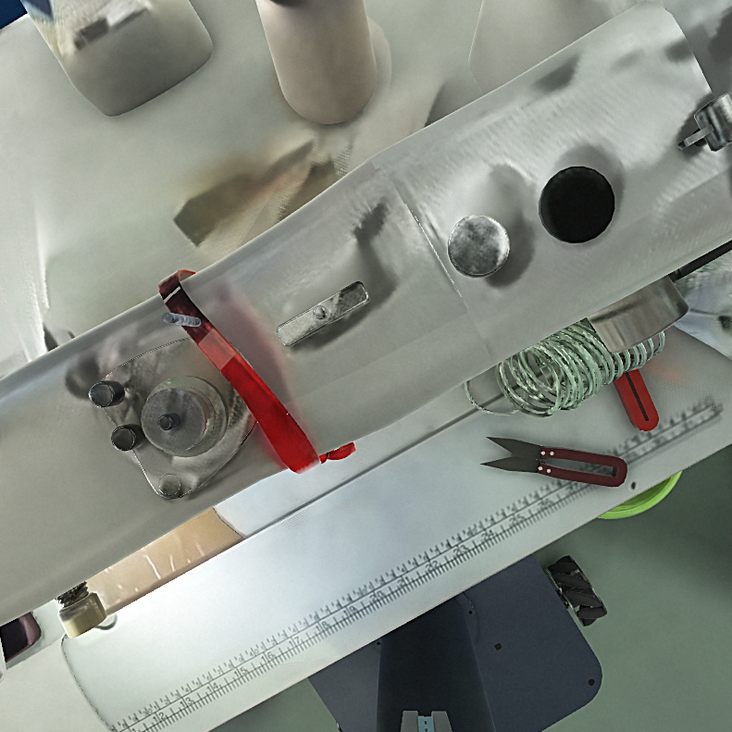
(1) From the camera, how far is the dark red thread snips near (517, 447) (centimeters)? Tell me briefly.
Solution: That's 38.0 centimetres.
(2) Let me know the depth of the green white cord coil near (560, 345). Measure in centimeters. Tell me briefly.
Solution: Roughly 30.6 centimetres from the viewpoint.
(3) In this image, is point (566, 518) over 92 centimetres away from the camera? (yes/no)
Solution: No
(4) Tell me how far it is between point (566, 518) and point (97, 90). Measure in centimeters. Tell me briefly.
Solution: Just about 46.1 centimetres.
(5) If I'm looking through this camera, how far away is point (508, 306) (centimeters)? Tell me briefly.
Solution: 17.6 centimetres.
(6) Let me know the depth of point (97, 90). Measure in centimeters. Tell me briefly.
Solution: The camera is 36.8 centimetres from point (97, 90).
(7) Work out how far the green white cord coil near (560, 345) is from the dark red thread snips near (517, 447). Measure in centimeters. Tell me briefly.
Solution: About 10.7 centimetres, straight-line.
